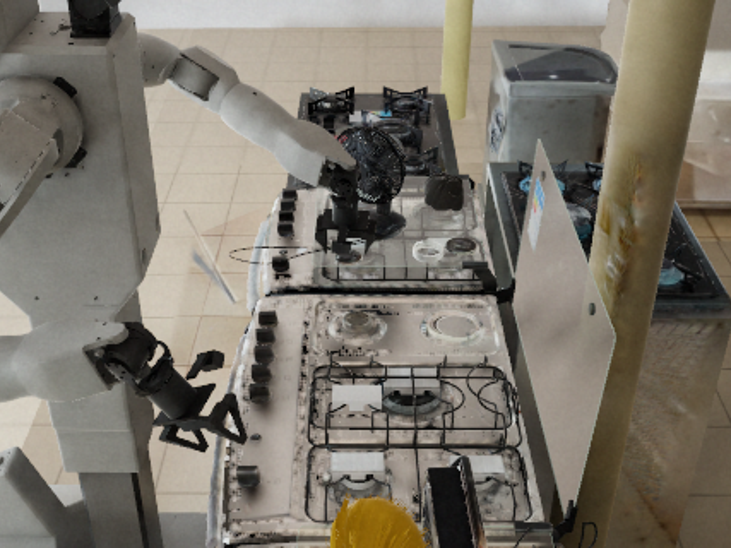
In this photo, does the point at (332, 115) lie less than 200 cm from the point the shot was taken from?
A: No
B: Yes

A

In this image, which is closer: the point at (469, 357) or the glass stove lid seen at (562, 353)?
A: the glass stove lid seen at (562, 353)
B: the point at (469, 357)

A

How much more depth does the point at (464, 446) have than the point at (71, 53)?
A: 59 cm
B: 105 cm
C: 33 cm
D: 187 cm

C

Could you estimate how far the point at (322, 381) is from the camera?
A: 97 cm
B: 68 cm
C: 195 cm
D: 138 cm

C

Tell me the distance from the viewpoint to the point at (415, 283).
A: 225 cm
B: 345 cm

A

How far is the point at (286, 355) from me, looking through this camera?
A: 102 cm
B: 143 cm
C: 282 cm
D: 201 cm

D

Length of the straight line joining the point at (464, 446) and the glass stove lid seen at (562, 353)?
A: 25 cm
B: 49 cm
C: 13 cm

A

